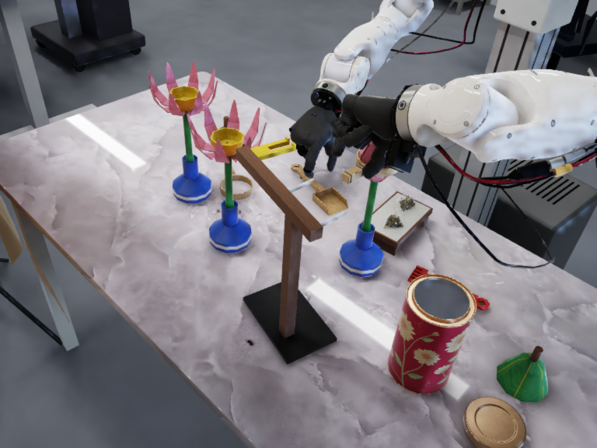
- which nearer the spot at (426, 362) or the vase seen at (197, 183): The spot at (426, 362)
- which farther the flower seen at (227, 148) or the red floral canister seen at (433, 351): The flower
- the spot at (455, 256) vs the gold round lid seen at (494, 432) depth delta: 31.5 cm
- sensor-to-stand seen at (272, 306) distance: 99.6 cm
- less depth (the green cone seen at (522, 375) vs the spot at (212, 288)): The green cone seen at (522, 375)
